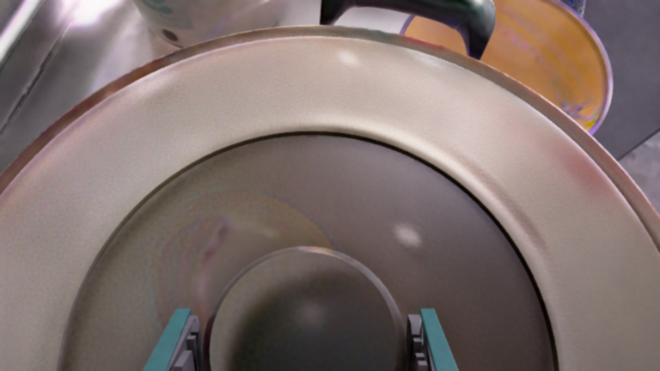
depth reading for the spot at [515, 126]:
8.1 inches
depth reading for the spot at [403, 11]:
11.5 inches
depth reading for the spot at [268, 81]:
8.2 inches
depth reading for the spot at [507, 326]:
6.4 inches
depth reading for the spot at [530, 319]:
6.5 inches
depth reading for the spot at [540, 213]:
7.2 inches
